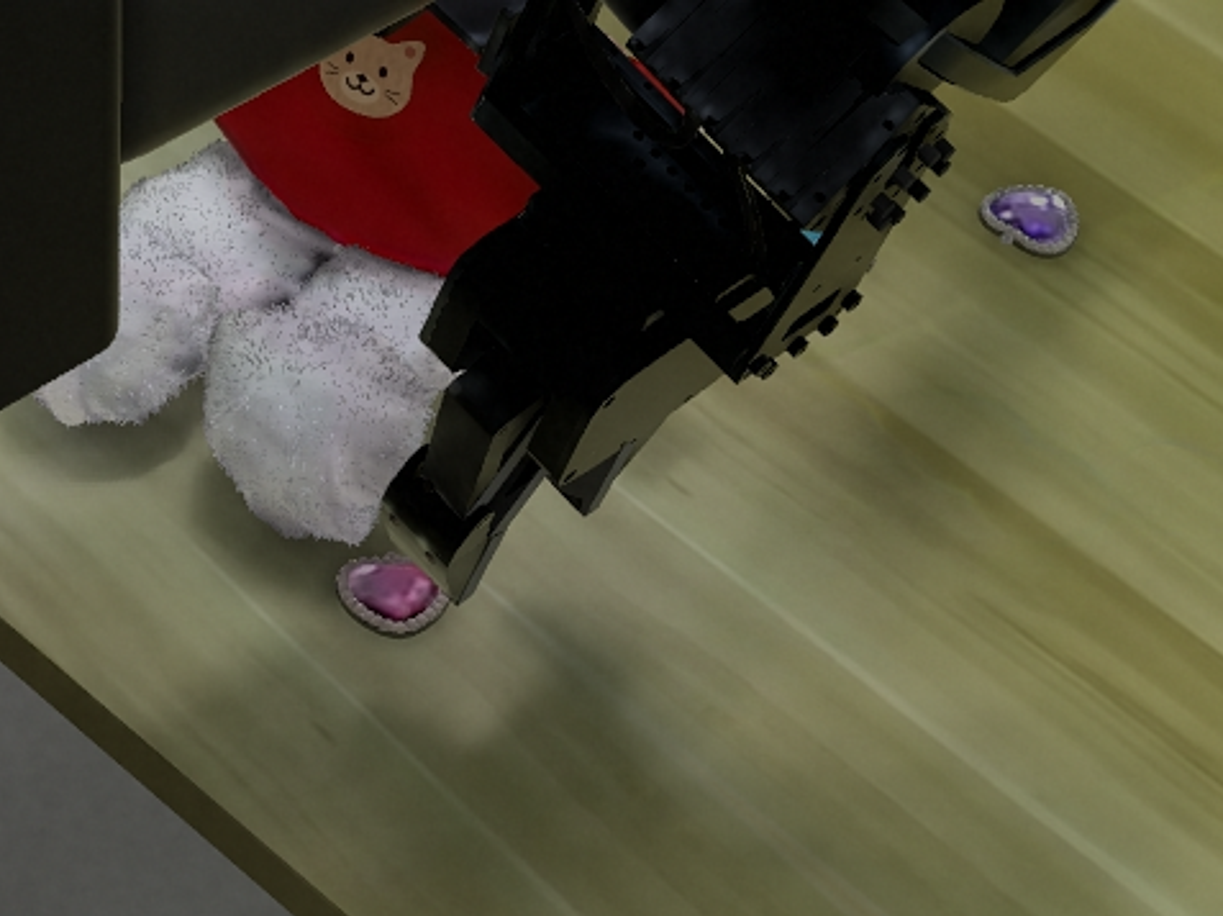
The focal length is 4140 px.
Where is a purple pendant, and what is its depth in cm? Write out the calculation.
Position in the image: (1042, 237)
Edges: (987, 196), (1076, 237)
Size in pixels = √((1076 − 987)² + (237 − 196)²) = 98 px
Physical size ≈ 3.3 cm
Depth = focal length × physical size ÷ size in pixels = 4140 × 3.3 ÷ 98 = 139.4 cm
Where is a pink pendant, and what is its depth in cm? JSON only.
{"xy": [393, 614], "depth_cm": 118.4}
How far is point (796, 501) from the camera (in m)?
1.24
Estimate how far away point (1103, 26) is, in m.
1.43
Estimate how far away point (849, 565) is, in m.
1.23
